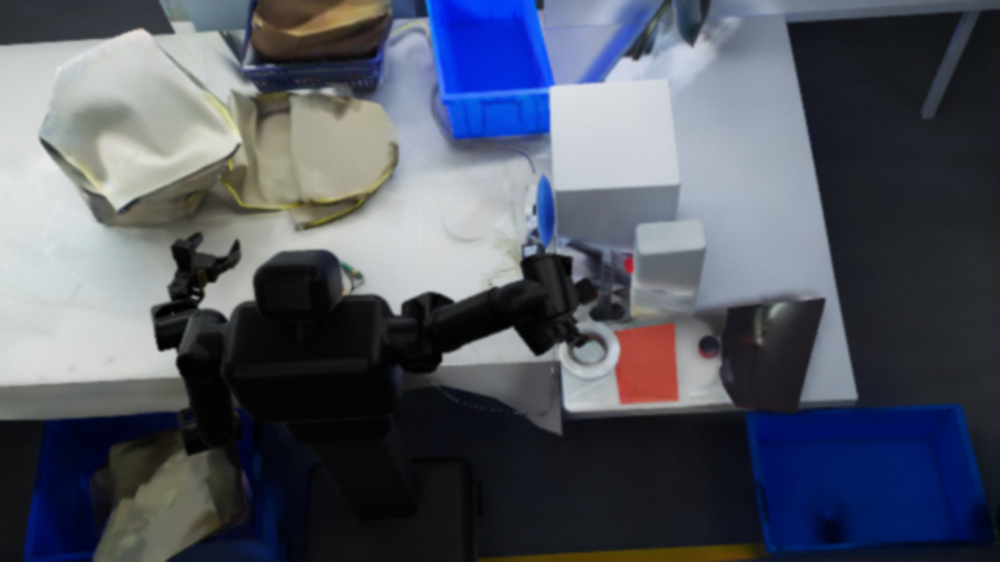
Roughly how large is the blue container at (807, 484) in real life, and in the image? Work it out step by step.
Physical span ≈ 61.1 cm
Opposite edges: (754, 486), (980, 477)
Apparent span = √((980 - 754)² + (486 - 477)²) = 226 px
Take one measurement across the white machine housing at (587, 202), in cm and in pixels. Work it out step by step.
Physical span ≈ 32.9 cm
Opposite edges: (536, 206), (679, 197)
Apparent span = √((679 - 536)² + (206 - 197)²) = 143 px
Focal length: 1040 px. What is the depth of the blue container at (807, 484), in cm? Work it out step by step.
Depth = focal length × physical span / apparent span = 1040 × 61.1 / 226 = 281.2 cm
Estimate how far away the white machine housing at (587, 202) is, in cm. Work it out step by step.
Depth = focal length × physical span / apparent span = 1040 × 32.9 / 143 = 239.3 cm
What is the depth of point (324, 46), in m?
2.949
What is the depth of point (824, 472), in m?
3.059
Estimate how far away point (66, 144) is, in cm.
264.1
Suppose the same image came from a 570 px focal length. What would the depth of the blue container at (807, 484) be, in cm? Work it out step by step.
Depth = focal length × physical span / apparent span = 570 × 61.1 / 226 = 154.1 cm
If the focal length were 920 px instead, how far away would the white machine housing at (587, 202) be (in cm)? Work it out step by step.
Depth = focal length × physical span / apparent span = 920 × 32.9 / 143 = 211.7 cm
